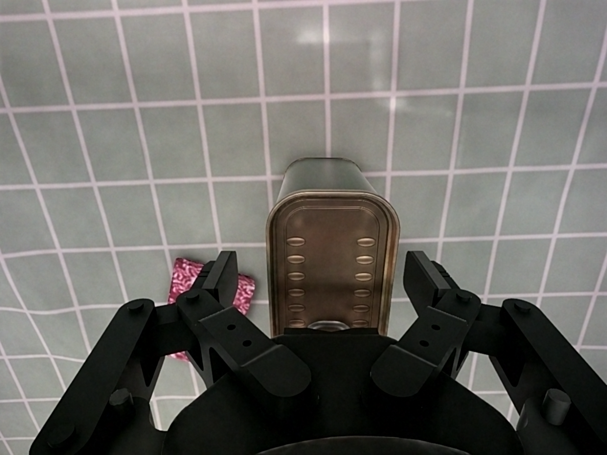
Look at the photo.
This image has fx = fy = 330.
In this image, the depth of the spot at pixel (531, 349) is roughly 0.099 m.
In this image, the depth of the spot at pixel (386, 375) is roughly 0.079 m.
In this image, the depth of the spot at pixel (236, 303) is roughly 0.240 m.
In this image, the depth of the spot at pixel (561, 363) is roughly 0.092 m.
